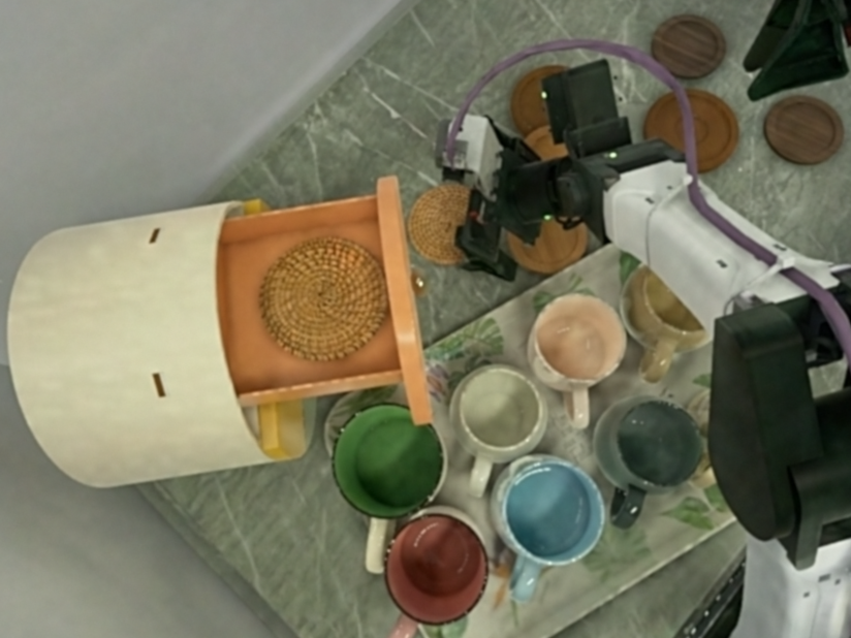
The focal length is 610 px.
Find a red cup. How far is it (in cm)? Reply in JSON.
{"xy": [432, 547], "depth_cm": 61.8}
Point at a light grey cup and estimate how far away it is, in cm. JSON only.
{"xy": [482, 414], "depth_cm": 64.8}
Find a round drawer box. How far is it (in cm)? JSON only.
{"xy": [182, 350], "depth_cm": 43.9}
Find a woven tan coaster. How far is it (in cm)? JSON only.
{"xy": [319, 284], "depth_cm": 51.2}
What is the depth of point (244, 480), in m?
0.658
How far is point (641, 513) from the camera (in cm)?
62.2
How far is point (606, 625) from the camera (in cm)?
60.6
